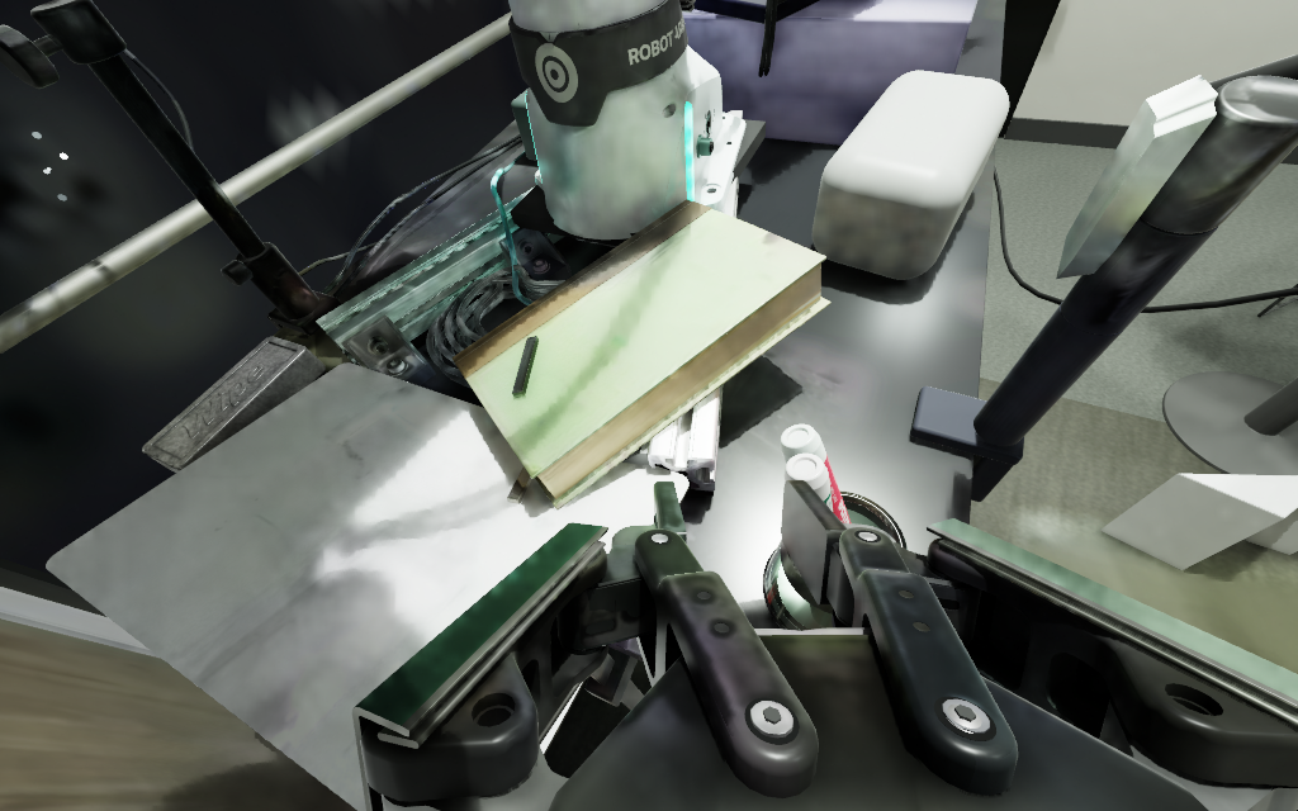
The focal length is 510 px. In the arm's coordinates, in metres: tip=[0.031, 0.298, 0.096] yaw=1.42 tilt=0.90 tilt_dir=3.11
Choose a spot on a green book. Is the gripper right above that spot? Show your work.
Green book: pixel (584, 375)
Where the gripper would land: (727, 622)
Offset right in the image ≈ -0.072 m
Offset up in the image ≈ 0.122 m
Image right, in the arm's axes = (cos(yaw), sin(yaw)) = (cos(1.42), sin(1.42)) = (0.150, 0.989)
Image up, in the arm's axes = (-sin(yaw), cos(yaw)) = (-0.989, 0.150)
Move = offset right × image right + offset up × image up = -0.072 × (0.150, 0.989) + 0.122 × (-0.989, 0.150) = (-0.131, -0.053) m
Target = tip + move = (0.031, 0.298) + (-0.131, -0.053) = (-0.100, 0.245) m
Distance to move = √((-0.131)² + (-0.053)²) = 0.141 m
Lined up (within 0.02 m)? 0.141 ≥ 0.02, so no
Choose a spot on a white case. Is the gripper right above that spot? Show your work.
White case: pixel (896, 150)
Where the gripper would land: (727, 622)
Offset right in the image ≈ 0.154 m
Offset up in the image ≈ 0.299 m
Image right, in the arm's axes = (cos(yaw), sin(yaw)) = (cos(1.42), sin(1.42)) = (0.150, 0.989)
Image up, in the arm's axes = (-sin(yaw), cos(yaw)) = (-0.989, 0.150)
Move = offset right × image right + offset up × image up = 0.154 × (0.150, 0.989) + 0.299 × (-0.989, 0.150) = (-0.273, 0.197) m
Target = tip + move = (0.031, 0.298) + (-0.273, 0.197) = (-0.242, 0.495) m
Distance to move = √((-0.273)² + 0.197²) = 0.337 m
Lined up (within 0.02 m)? 0.337 ≥ 0.02, so no
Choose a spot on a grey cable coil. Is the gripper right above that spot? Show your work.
Grey cable coil: pixel (460, 304)
Where the gripper would land: (727, 622)
Offset right in the image ≈ -0.196 m
Offset up in the image ≈ 0.249 m
Image right, in the arm's axes = (cos(yaw), sin(yaw)) = (cos(1.42), sin(1.42)) = (0.150, 0.989)
Image up, in the arm's axes = (-sin(yaw), cos(yaw)) = (-0.989, 0.150)
Move = offset right × image right + offset up × image up = -0.196 × (0.150, 0.989) + 0.249 × (-0.989, 0.150) = (-0.276, -0.156) m
Target = tip + move = (0.031, 0.298) + (-0.276, -0.156) = (-0.245, 0.142) m
Distance to move = √((-0.276)² + (-0.156)²) = 0.317 m
Lined up (within 0.02 m)? 0.317 ≥ 0.02, so no
